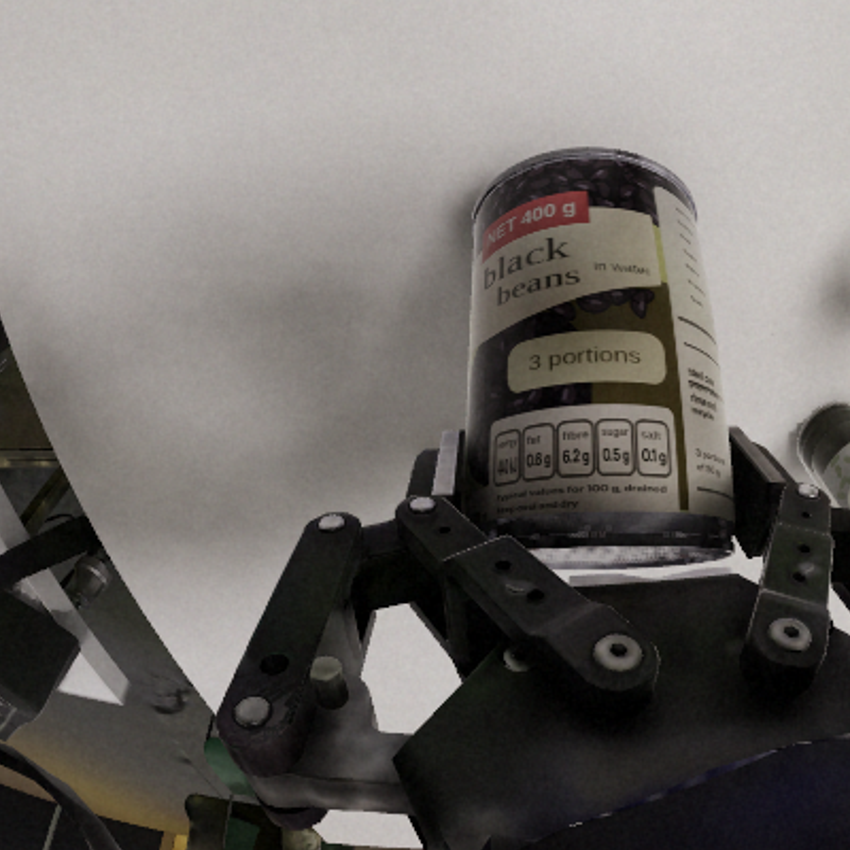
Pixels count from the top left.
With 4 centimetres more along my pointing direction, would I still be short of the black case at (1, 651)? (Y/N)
N
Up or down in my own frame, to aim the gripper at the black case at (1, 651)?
down
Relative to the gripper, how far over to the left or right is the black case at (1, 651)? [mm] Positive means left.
351
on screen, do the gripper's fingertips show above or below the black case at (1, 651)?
above
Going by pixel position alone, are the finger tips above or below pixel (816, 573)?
above
